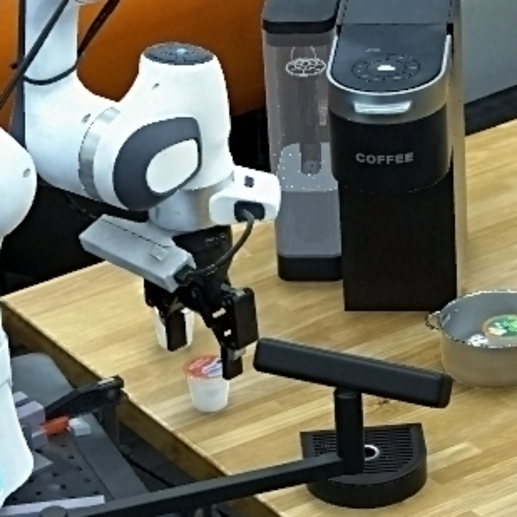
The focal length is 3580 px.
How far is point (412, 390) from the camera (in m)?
2.96
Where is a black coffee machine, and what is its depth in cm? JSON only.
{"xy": [407, 134], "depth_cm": 357.2}
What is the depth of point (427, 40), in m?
3.65
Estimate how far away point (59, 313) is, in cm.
386.1
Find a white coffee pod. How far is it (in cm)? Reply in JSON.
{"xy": [201, 380], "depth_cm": 362.3}
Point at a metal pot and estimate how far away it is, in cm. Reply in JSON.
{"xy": [459, 317], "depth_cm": 370.2}
